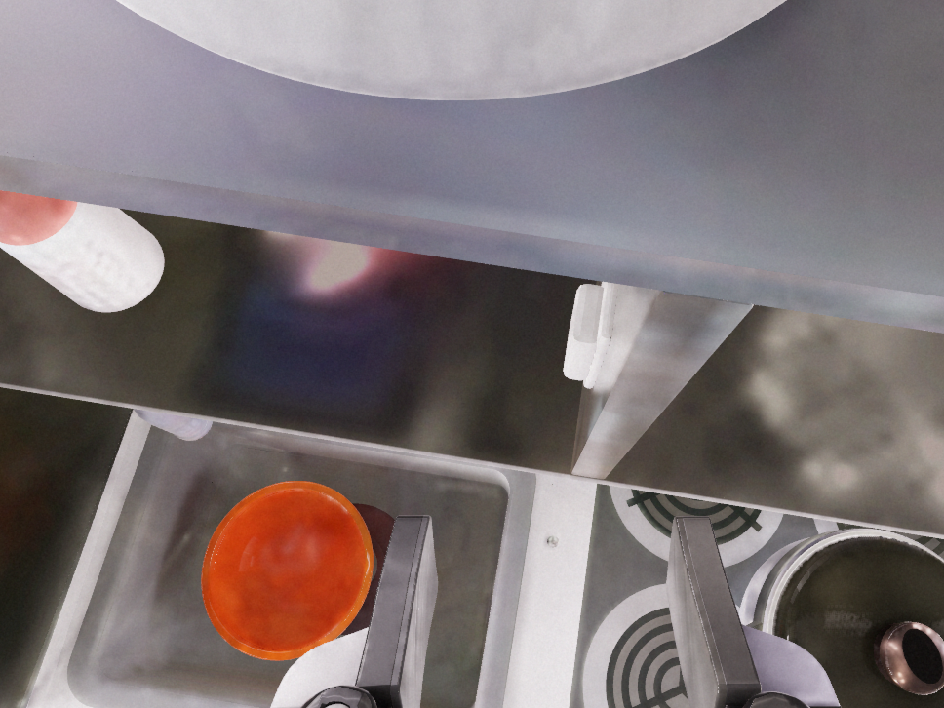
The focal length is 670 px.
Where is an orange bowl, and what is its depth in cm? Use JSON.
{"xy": [289, 544], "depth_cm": 47.3}
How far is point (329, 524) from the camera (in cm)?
47.2
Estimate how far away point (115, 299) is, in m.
0.229
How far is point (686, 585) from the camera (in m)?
0.118
